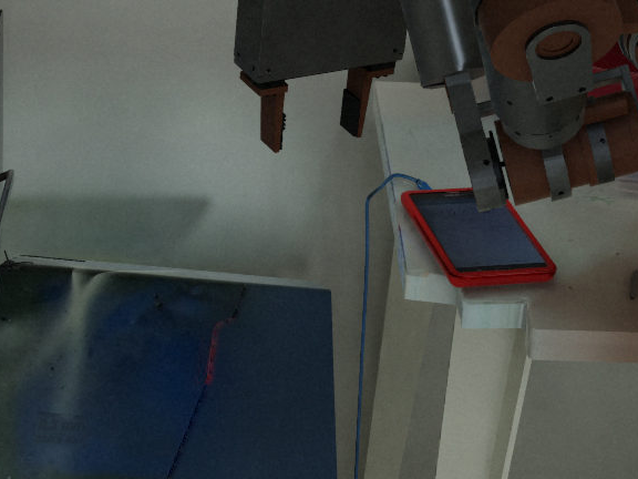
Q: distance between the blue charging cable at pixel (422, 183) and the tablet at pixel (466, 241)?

0.4 feet

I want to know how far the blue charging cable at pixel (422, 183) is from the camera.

7.4 feet

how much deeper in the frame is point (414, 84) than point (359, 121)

2.1 feet

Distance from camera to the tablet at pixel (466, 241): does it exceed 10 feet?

no

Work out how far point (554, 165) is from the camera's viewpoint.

5.4 feet

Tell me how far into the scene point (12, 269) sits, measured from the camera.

7.9 feet

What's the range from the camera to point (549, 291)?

6.8 feet

